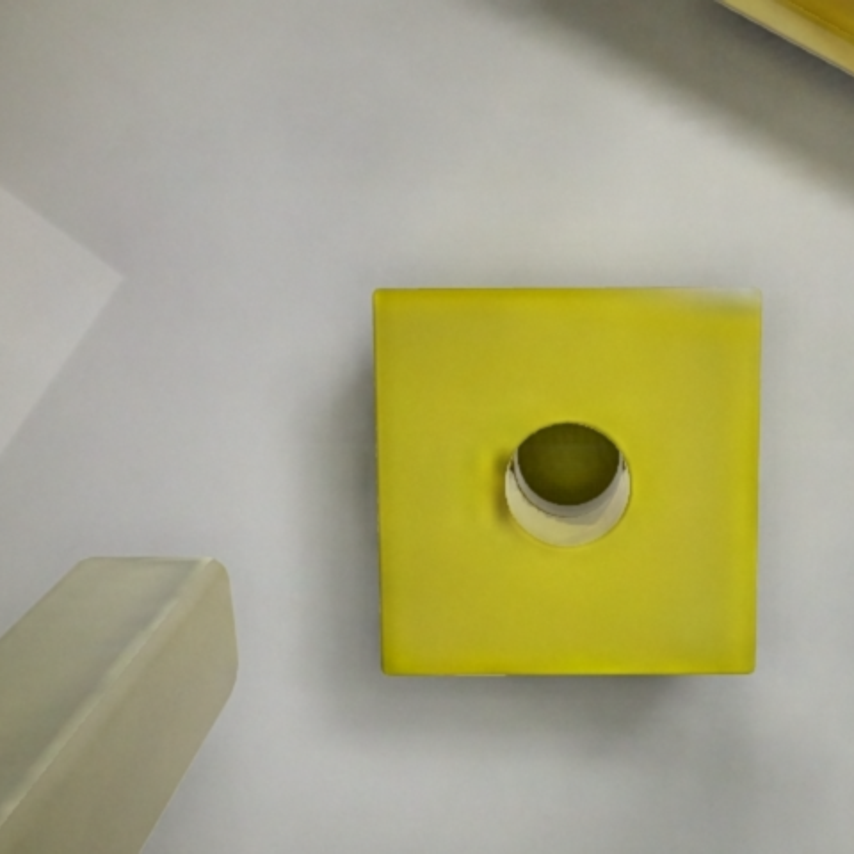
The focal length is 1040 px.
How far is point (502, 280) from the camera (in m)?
0.162
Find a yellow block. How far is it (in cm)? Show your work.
Position in the image: (634, 584)
Opposite edges: (566, 288), (569, 673)
Span in the image = √((569 - 566)² + (673 - 288)²) = 385 px
Real span ≈ 5.1 cm
Depth = focal length · real span / span in the image = 1040 · 5.1 / 385 = 13.8 cm
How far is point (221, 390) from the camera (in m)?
0.164
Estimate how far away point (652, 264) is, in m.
0.161
